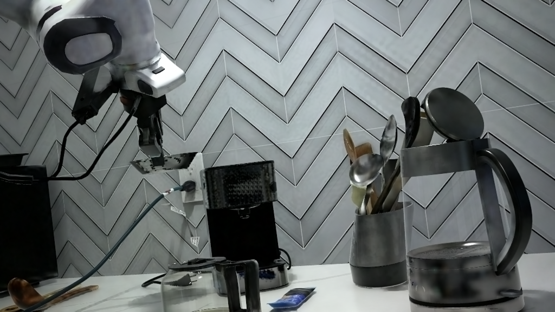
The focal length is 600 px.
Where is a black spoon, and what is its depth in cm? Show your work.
Location: (414, 113)
Edges: (410, 96), (413, 143)
Apparent span = sqrt((413 - 410)**2 + (143 - 96)**2) = 47 px
Real span ~ 7.8 cm
Depth = focal length * real span / apparent span = 600 * 7.8 / 47 = 99.6 cm
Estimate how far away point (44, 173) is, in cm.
171.0
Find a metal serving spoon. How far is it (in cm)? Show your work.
Location: (362, 174)
Edges: (349, 177), (372, 185)
Apparent span = sqrt((372 - 349)**2 + (185 - 177)**2) = 24 px
Real span ~ 4.2 cm
Depth = focal length * real span / apparent span = 600 * 4.2 / 24 = 105.0 cm
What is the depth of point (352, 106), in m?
1.369
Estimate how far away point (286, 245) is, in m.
1.451
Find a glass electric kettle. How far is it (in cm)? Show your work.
Location: (444, 254)
Edges: (460, 92), (473, 306)
Apparent span = sqrt((473 - 460)**2 + (306 - 92)**2) = 214 px
Real span ~ 29.7 cm
Depth = focal length * real span / apparent span = 600 * 29.7 / 214 = 83.3 cm
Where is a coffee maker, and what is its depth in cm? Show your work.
Location: (249, 184)
Edges: (207, 232), (275, 224)
Apparent span = sqrt((275 - 207)**2 + (232 - 224)**2) = 68 px
Real span ~ 14.4 cm
Depth = focal length * real span / apparent span = 600 * 14.4 / 68 = 127.1 cm
